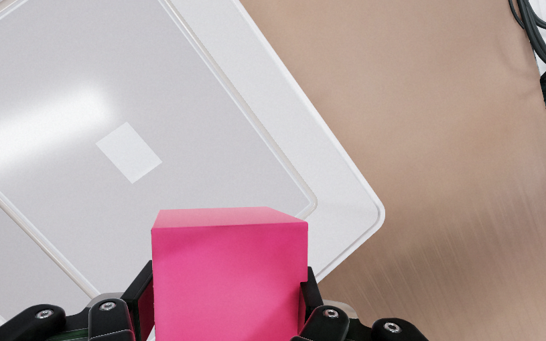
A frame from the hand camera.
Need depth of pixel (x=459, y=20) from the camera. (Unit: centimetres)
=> It's about 39.3cm away.
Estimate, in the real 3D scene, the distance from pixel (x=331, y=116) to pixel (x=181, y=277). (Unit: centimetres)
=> Straight line: 26.6cm.
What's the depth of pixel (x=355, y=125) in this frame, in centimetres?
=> Approximately 35.9cm.
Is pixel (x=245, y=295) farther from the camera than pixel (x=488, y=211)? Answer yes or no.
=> no
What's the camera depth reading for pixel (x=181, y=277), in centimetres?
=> Estimated at 12.0cm.
